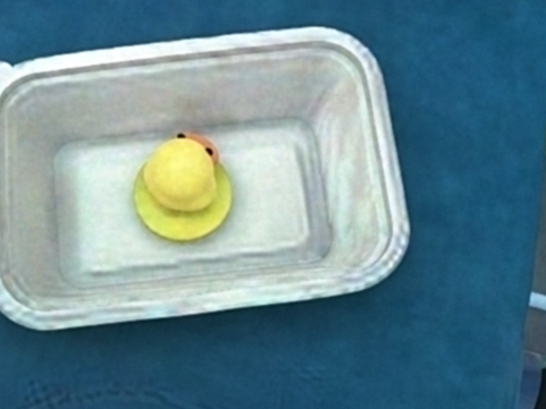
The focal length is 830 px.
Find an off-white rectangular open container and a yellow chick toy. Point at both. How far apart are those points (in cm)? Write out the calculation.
Off-white rectangular open container: pixel (349, 231), depth ≈ 39.0 cm
Yellow chick toy: pixel (185, 168), depth ≈ 37.5 cm
Gap across the image ≈ 8.3 cm
Depth gap = 39.0 − 37.5 = 1.5 cm
Distance = √(gap across the image² + depth gap²) = √(8.3² + 1.5²) = 8.4 cm
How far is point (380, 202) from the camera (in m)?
0.37
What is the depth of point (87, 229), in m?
0.41
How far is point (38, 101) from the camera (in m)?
0.39
